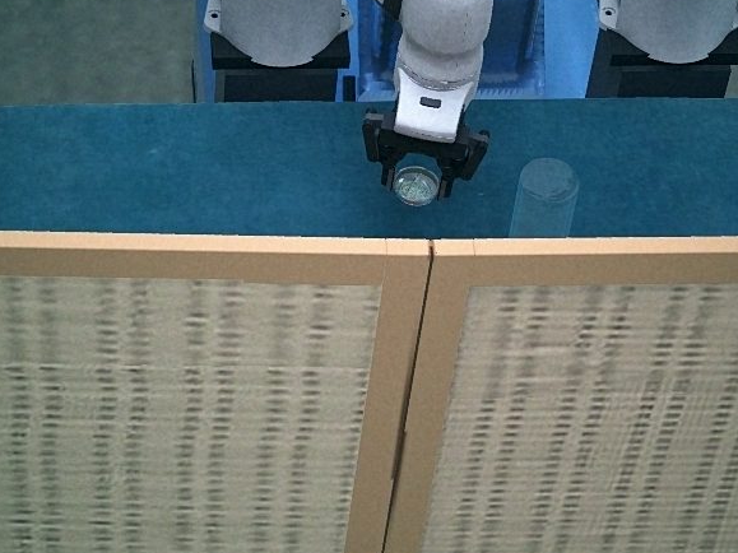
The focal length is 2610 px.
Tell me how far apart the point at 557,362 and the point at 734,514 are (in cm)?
27.2

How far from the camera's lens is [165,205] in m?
3.086

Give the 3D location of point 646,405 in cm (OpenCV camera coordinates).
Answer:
(21.2, 9.9, 199.2)

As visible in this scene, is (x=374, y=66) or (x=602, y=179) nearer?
(x=602, y=179)

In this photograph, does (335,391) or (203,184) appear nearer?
(335,391)

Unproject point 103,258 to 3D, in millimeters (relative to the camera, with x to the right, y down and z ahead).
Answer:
(-183, -13, 1809)

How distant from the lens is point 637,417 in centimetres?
200.3

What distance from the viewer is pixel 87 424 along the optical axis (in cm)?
196.1

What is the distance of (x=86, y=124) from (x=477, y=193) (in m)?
0.479

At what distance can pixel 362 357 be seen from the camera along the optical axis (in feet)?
6.266

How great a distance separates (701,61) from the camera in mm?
3298

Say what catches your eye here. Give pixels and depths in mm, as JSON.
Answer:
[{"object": "clear cylindrical container", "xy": [534, 212], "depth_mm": 2900}, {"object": "small metal strainer", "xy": [412, 193], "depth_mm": 2857}]

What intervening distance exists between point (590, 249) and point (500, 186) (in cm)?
131.3

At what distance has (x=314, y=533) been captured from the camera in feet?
6.854

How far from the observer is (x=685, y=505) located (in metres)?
2.105

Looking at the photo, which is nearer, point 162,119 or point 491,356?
point 491,356

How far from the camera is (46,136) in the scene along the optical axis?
3139 mm

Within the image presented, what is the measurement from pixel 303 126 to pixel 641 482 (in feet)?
3.930
